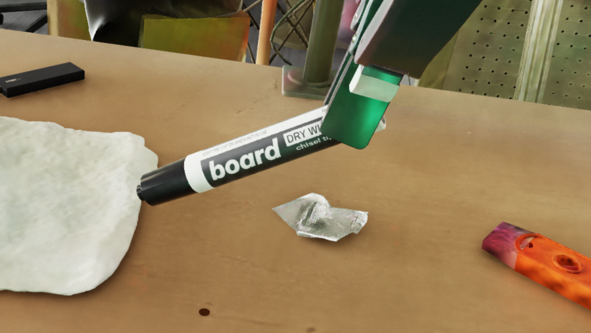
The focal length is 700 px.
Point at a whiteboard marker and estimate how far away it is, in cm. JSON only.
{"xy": [206, 176], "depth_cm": 31.9}
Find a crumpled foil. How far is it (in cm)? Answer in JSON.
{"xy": [312, 213], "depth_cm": 56.7}
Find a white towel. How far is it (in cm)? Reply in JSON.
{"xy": [34, 215], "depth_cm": 51.7}
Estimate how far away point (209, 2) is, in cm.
113.6
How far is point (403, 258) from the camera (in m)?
0.54
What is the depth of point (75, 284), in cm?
45.6
